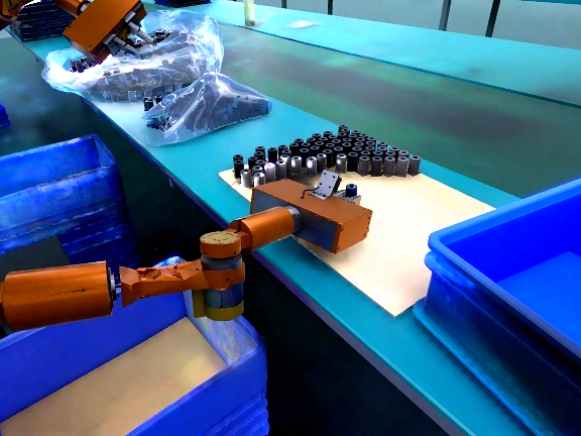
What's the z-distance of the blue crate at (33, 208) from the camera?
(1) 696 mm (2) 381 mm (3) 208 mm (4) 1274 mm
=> 4
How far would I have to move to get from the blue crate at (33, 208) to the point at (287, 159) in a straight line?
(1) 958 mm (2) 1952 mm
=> 1
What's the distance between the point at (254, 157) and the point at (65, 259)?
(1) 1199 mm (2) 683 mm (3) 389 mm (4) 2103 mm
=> 2
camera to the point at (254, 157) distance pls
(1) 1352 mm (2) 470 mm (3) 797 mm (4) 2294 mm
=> 3
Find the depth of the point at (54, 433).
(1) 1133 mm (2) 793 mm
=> 2
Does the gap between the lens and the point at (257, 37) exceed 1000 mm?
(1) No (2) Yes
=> 2
